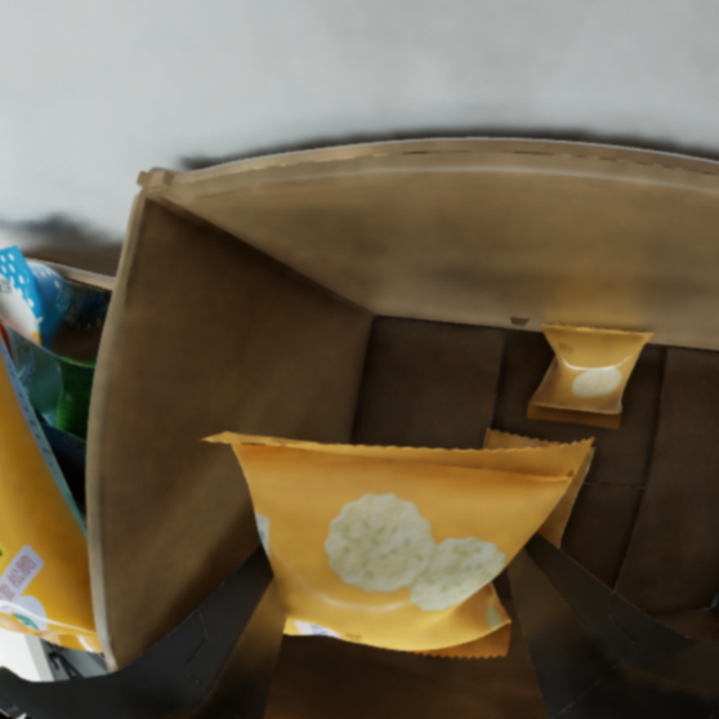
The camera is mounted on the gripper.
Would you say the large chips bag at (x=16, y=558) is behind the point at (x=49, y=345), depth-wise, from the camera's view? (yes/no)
no
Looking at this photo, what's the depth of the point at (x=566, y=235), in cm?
~6.5 cm
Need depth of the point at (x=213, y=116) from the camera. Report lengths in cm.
~6.4 cm
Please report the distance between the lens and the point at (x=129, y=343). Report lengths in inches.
~3.4 in
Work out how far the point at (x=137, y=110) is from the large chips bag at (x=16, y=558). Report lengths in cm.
~16.4 cm
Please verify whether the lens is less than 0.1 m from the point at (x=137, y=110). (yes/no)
yes
